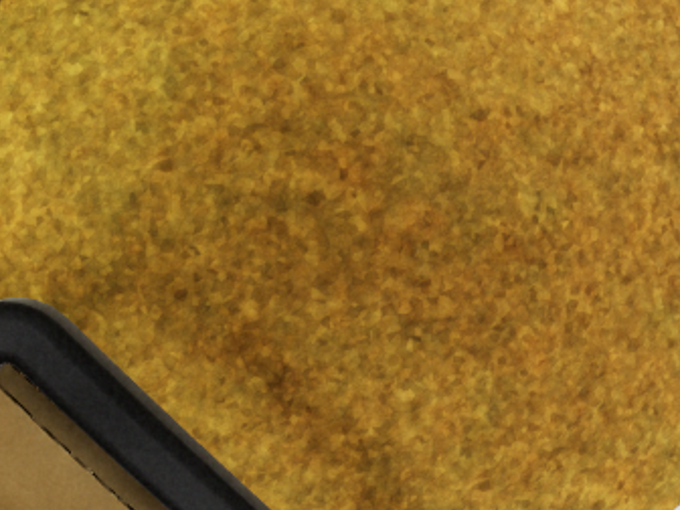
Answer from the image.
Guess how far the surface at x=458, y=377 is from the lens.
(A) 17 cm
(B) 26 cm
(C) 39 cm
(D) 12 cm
C
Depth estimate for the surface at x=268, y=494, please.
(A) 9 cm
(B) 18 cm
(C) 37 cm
C
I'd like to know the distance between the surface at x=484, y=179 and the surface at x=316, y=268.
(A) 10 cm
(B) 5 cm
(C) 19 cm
A
